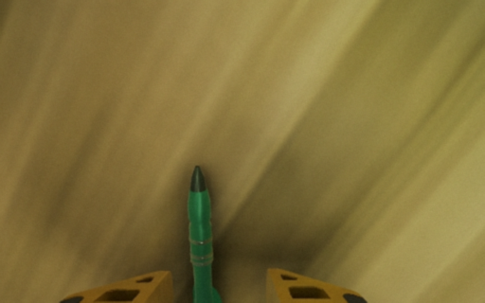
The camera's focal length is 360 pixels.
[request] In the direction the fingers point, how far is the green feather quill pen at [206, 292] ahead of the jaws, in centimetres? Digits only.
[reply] 0.6
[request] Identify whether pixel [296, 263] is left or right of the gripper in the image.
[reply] right
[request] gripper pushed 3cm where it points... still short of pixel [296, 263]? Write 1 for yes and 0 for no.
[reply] 0
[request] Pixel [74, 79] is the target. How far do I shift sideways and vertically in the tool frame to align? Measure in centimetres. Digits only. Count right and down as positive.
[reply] -4.9, -7.7
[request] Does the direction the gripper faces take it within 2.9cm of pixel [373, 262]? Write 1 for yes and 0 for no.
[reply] 0
